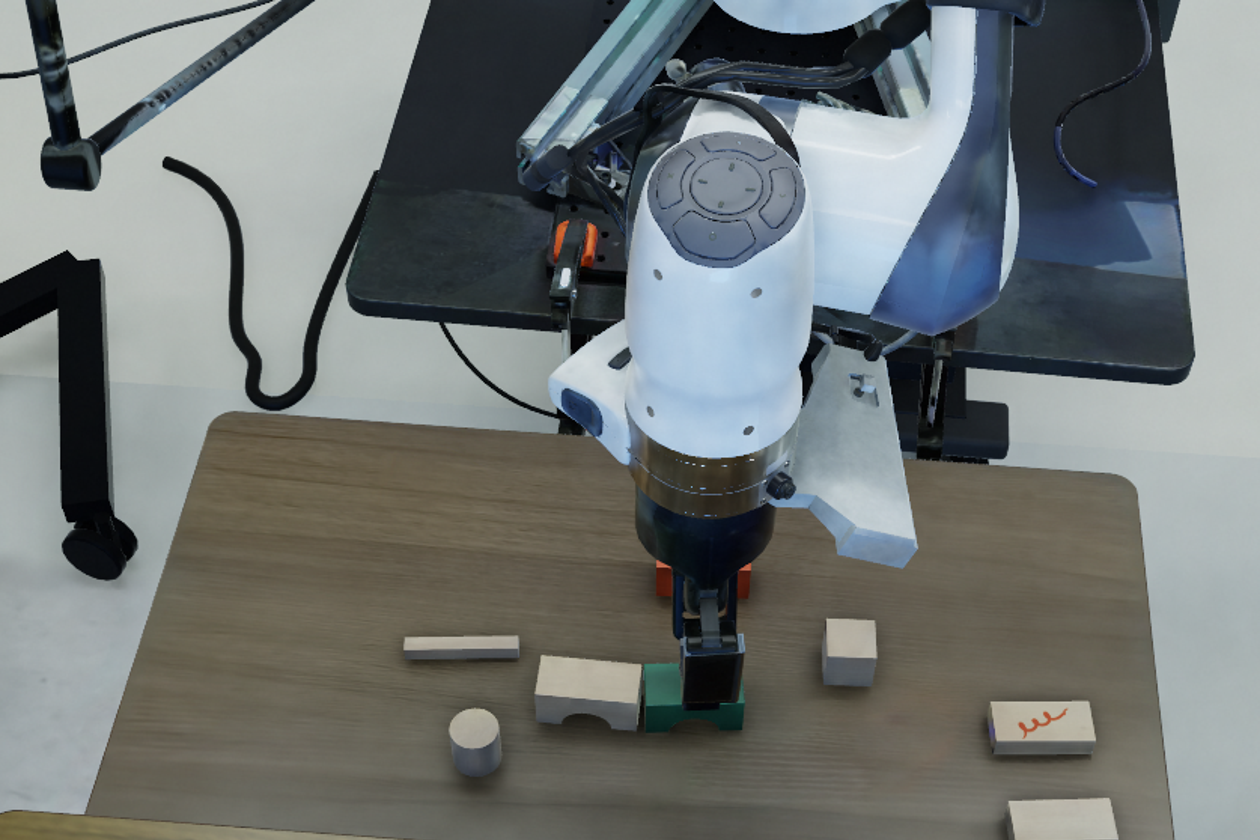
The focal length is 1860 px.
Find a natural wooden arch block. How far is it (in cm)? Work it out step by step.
Pixel: (614, 685)
Opposite edges: (536, 688), (641, 697)
Apparent size = √((641 − 536)² + (697 − 688)²) = 105 px
Actual size ≈ 6.3 cm
Distance from the camera = focal length × actual size ÷ apparent size = 1860 × 6.3 ÷ 105 = 111.6 cm
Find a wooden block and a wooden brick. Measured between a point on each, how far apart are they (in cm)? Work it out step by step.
Wooden block: pixel (1028, 819), depth ≈ 106.9 cm
Wooden brick: pixel (1060, 729), depth ≈ 110.9 cm
Difference across the image ≈ 5.5 cm
Depth difference = 110.9 − 106.9 = 4.0 cm
Straight-line distance = √(difference across the image² + depth difference²) = √(5.5² + 4.0²) = 6.8 cm
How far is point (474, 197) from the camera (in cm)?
138.3
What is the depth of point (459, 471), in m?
1.244
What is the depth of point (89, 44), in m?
2.670
